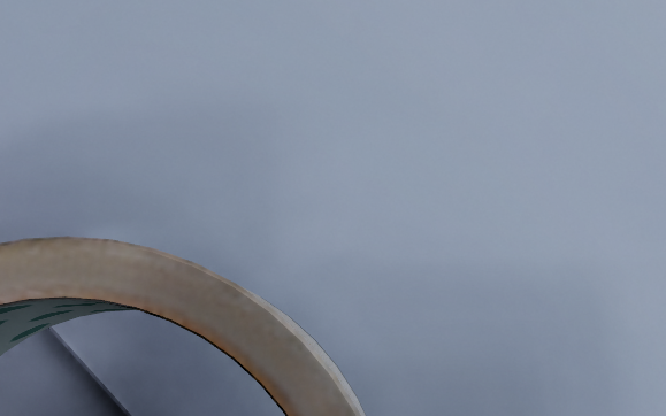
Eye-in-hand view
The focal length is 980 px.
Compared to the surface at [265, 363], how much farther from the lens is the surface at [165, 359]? Around 9.9cm, I think.
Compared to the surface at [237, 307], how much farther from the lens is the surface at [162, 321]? Around 9.9cm, I think.
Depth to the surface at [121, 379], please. The depth is 23.1cm.
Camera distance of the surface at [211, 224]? 23.8cm from the camera.
